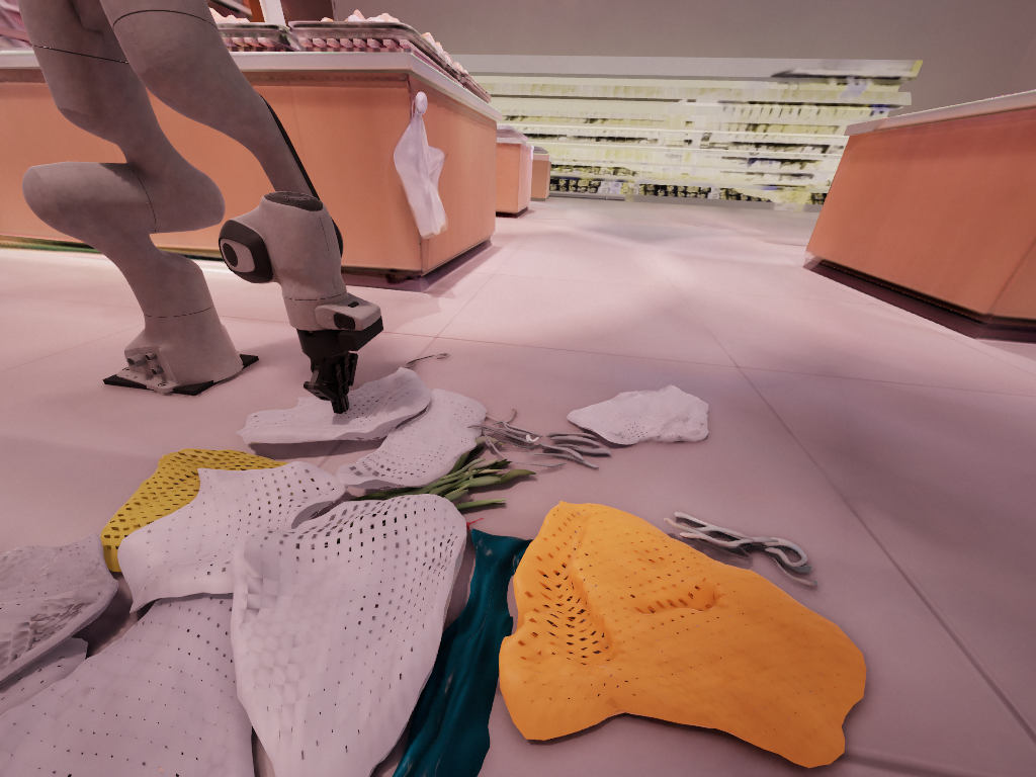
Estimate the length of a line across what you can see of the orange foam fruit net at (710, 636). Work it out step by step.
Physical size ~ 33.1 cm
Opposite edges: (518, 617), (860, 651)
Size in the image = sqrt((860 - 518)**2 + (651 - 617)**2) = 344 px
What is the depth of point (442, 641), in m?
0.378
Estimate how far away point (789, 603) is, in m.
0.403
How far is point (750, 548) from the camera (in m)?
0.493
